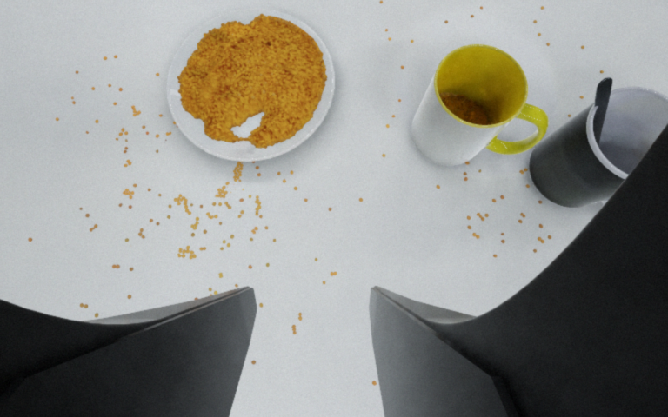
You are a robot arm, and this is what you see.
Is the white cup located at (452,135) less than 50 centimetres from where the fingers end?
Yes
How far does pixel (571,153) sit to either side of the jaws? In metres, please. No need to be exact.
0.22 metres to the right, approximately.
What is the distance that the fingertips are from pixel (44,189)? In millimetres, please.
410 millimetres, roughly.
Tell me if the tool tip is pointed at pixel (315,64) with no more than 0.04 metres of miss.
Yes
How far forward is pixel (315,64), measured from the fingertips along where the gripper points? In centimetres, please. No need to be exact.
Around 35 centimetres forward.
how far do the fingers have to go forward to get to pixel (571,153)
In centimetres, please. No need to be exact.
21 centimetres.
